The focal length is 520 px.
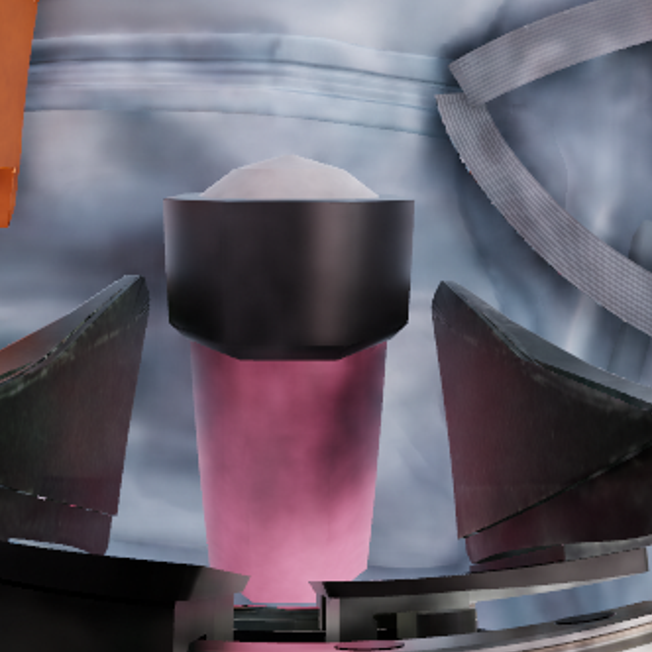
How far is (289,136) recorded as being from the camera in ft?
0.579

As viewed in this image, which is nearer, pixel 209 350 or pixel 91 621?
pixel 91 621

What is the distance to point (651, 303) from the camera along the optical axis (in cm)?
14.2

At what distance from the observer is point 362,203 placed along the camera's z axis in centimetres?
11.4

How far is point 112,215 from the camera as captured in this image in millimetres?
171

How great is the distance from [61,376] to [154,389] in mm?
104

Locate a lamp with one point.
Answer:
(270,317)

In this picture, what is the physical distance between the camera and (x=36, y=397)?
7.8cm

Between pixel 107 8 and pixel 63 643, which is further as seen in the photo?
pixel 107 8

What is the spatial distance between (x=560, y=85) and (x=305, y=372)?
13.0 centimetres

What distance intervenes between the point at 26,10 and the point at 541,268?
7.96 inches

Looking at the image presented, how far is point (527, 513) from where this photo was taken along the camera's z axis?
0.093 metres

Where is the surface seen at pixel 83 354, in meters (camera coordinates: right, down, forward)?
(-0.050, 0.006, 0.099)

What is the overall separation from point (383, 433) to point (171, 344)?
0.303ft

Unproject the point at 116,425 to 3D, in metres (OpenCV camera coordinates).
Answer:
(-0.053, 0.025, 0.123)

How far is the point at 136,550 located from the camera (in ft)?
0.679

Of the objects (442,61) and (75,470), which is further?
(442,61)

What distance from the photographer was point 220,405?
13.5cm
